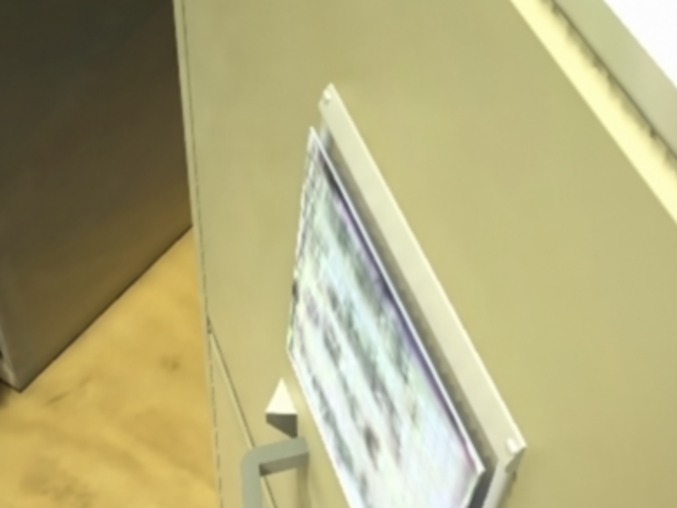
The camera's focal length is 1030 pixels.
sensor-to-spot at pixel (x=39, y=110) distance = 79.4 centimeters
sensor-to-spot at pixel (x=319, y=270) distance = 22.5 centimeters
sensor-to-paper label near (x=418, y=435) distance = 18.6 centimeters
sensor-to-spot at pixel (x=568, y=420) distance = 13.6 centimeters
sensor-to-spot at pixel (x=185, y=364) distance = 98.0 centimeters
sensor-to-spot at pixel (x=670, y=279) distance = 10.5 centimeters
